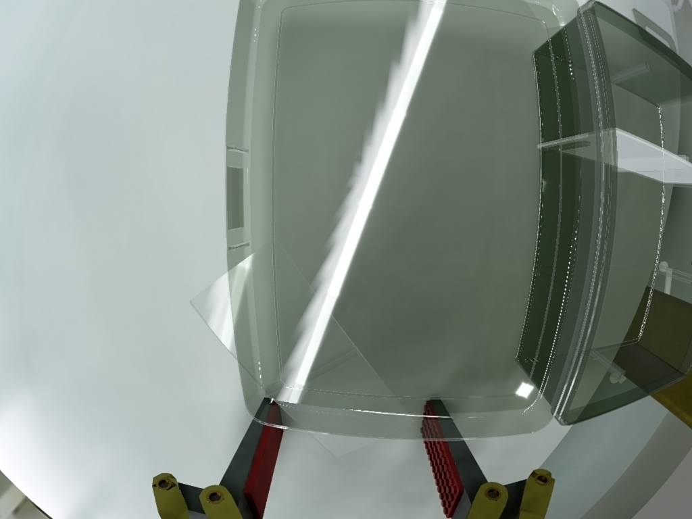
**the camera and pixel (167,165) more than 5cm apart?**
yep

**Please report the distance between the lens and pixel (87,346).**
Somewhere near 13.2cm.

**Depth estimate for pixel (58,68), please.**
Looks like 9.7cm.

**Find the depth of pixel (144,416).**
Depth: 14.1cm.

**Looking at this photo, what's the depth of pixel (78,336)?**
Close to 13.1cm.

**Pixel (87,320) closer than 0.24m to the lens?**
yep

